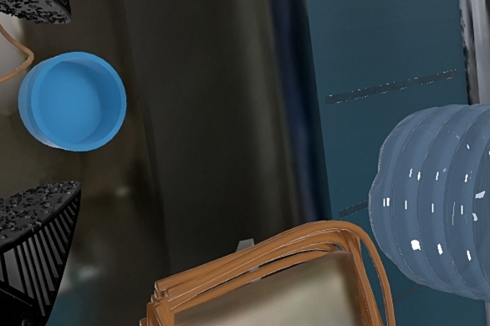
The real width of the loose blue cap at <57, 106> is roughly 0.035 metres.
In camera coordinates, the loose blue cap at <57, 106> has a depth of 0.217 metres.
